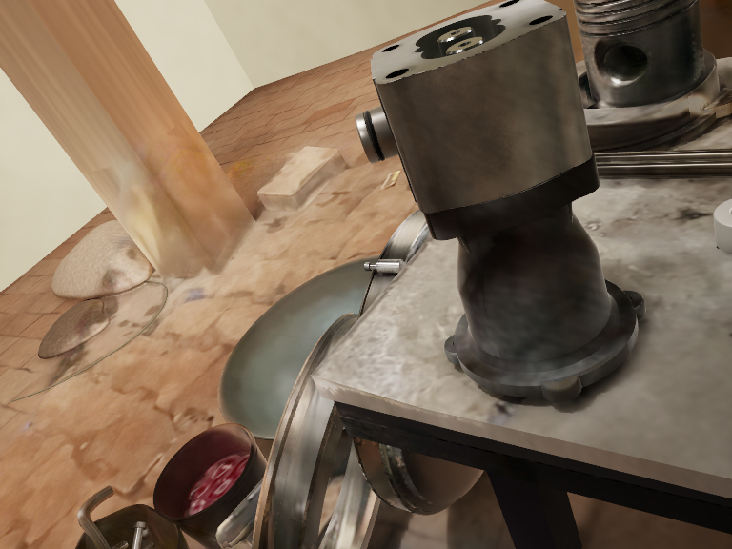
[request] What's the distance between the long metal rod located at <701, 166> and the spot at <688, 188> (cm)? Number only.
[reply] 2.0
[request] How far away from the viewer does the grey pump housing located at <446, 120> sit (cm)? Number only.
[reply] 28.3
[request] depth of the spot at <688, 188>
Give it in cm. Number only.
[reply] 47.6
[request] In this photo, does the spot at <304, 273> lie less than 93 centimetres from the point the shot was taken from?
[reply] nope
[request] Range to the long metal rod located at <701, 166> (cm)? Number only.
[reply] 47.6
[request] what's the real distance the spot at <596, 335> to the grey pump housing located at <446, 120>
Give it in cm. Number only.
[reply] 15.1
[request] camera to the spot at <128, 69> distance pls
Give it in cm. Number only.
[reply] 150.8
